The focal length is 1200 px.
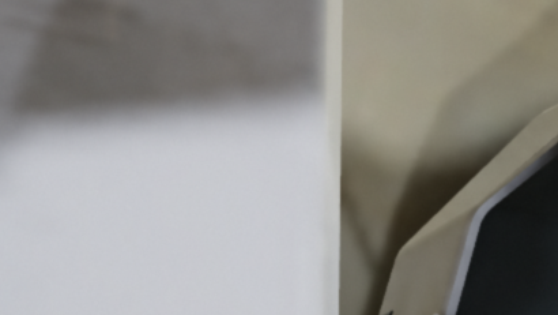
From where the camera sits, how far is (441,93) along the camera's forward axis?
67.5 centimetres

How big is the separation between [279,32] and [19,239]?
6.4cm

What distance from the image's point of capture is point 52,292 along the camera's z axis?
110 mm

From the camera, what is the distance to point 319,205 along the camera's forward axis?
0.452 feet

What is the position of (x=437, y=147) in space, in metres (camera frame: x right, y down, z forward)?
(0.088, -0.005, 0.665)

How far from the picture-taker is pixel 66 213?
12.1 centimetres

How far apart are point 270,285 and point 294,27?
59 millimetres

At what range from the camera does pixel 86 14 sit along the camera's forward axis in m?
0.16

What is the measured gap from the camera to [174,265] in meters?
0.12

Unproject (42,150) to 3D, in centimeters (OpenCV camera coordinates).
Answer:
(-2.5, -0.1, 12.9)

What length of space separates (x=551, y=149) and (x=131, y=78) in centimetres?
40.1

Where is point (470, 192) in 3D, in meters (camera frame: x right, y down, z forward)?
(0.093, 0.017, 0.582)

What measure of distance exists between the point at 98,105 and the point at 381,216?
51.3 cm

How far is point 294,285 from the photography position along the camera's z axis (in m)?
0.12

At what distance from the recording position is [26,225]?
117 millimetres

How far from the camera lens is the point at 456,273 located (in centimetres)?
49.6

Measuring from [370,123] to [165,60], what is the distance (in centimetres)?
51.1
